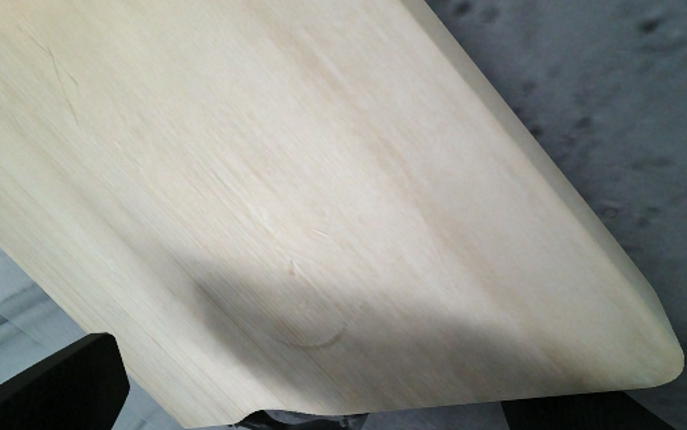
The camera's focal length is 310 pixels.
Pixel (246, 229) sits 0.077 m from the camera.
The picture puts pixel (34, 28) at a depth of 0.076 m.
Between pixel (152, 132) and pixel (263, 235), the distance is 0.036 m.
As the crow flies, pixel (246, 229) to pixel (491, 184) is 0.056 m.
The camera is separated from pixel (152, 132) by 0.075 m.
The real-world distance between pixel (499, 265) and pixel (215, 352) is approximately 0.116 m.
From the viewpoint of this photo, pixel (215, 352) is 0.125 m away.
